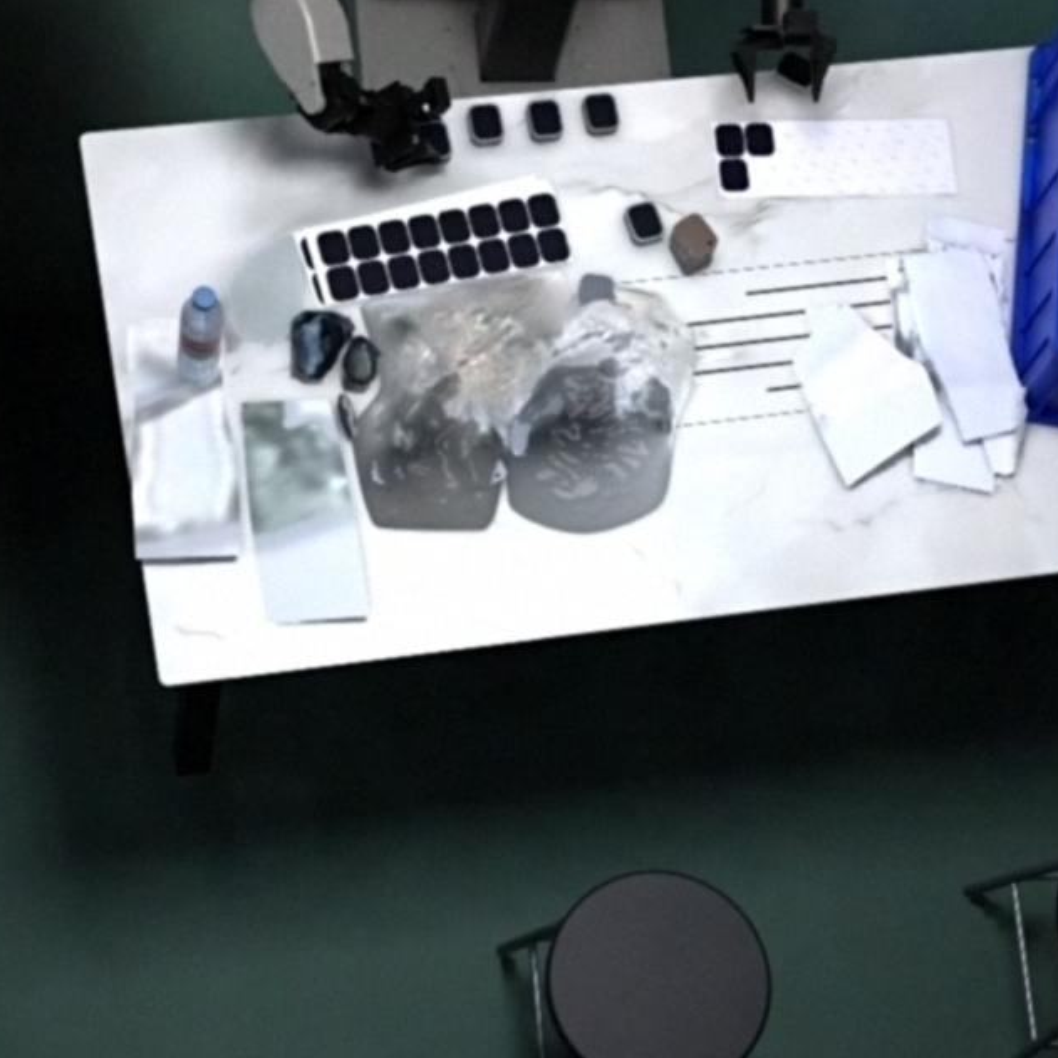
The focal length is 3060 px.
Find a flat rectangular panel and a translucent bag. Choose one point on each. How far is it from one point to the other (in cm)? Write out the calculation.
Flat rectangular panel: pixel (284, 480), depth: about 408.4 cm
Translucent bag: pixel (433, 436), depth: about 410.0 cm
Gap across the image: about 20.7 cm
Depth gap = 410.0 - 408.4 = 1.6 cm
Total distance = sqrt(gap across the image^2 + depth gap^2) = sqrt(20.7^2 + 1.6^2) = 20.8 cm
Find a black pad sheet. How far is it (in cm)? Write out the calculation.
Pixel: (404, 237)
Opposite edges: (315, 267), (561, 222)
Size in the image = sqrt((561 - 315)^2 + (267 - 222)^2) = 250 px
Actual size: about 35.1 cm
Depth = focal length * actual size / size in the image = 3060 * 35.1 / 250 = 429.6 cm
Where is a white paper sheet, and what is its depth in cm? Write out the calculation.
Pixel: (840, 363)
Opposite edges: (810, 406), (911, 358)
Size in the image = sqrt((911 - 810)^2 + (406 - 358)^2) = 112 px
Actual size: about 15.7 cm
Depth = focal length * actual size / size in the image = 3060 * 15.7 / 112 = 428.9 cm
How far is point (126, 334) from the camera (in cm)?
411.7
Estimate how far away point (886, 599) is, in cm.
497.2
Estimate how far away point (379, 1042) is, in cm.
462.7
